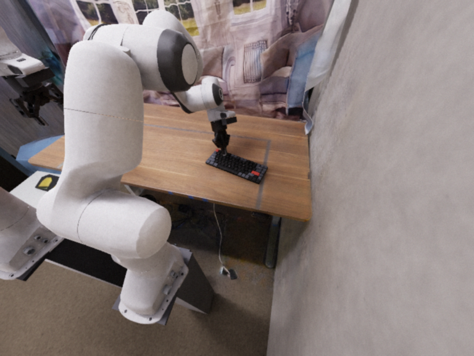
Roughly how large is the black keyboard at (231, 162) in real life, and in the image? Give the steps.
Actual span ≈ 30.4 cm
Edges: (211, 155), (264, 175)
Span in pixels = sqrt((264 - 211)^2 + (175 - 155)^2) = 57 px
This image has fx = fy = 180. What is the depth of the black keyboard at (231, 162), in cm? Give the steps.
Depth = focal length * actual span / span in pixels = 180 * 30.4 / 57 = 96.0 cm
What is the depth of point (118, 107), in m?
0.270
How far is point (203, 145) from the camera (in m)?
1.028
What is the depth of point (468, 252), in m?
0.180
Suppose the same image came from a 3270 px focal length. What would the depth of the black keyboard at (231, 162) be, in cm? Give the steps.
Depth = focal length * actual span / span in pixels = 3270 * 30.4 / 57 = 1744.0 cm
